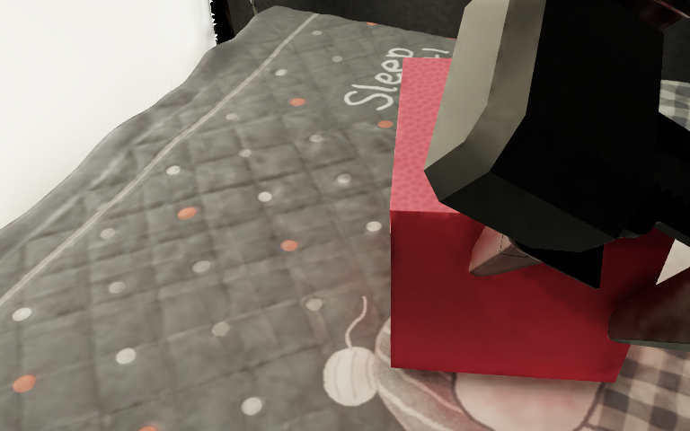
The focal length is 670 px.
What's the distance from my viewpoint to the spot at [313, 353]? (Unit: meters) Just the number. 0.322
Please report the distance between the lens and the spot at [286, 102]. (Unit: meters) Just the number. 0.478
Would you say the spot at [546, 308] or the spot at [203, 194] is farther from the camera? spot at [203, 194]
Estimate the camera's range to the spot at [549, 175]. (Unit: meters) Just the number. 0.135
